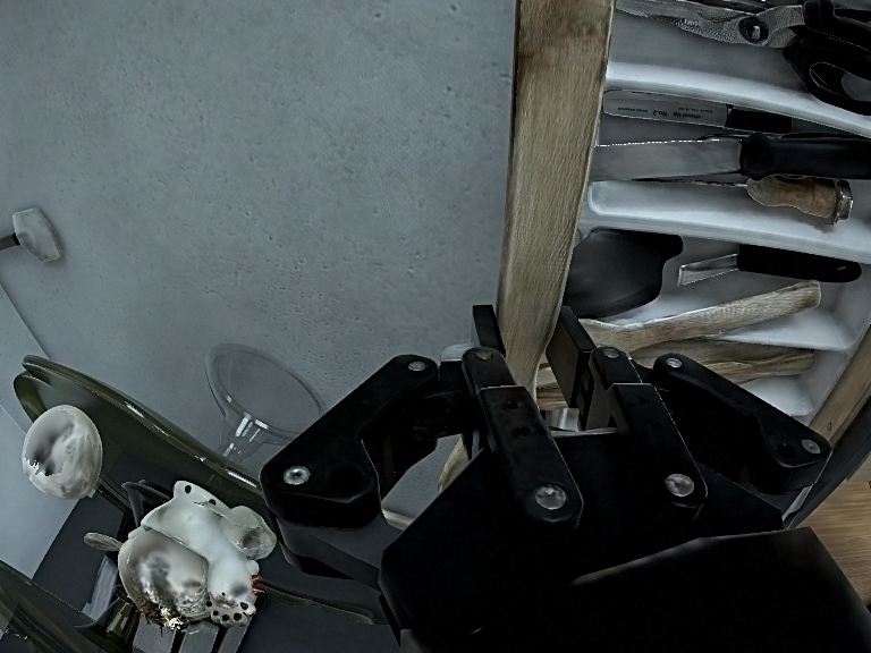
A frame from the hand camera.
Input: Determine which is closer to the fingertips between the black kitchen scissors at pixel (825,17) and the wooden utensil at pixel (696,324).
A: the black kitchen scissors
B: the wooden utensil
Output: B
Input: Is the black handled knife at pixel (691,161) within a radius of 9 cm around the gripper fingertips?
A: No
B: Yes
Output: A
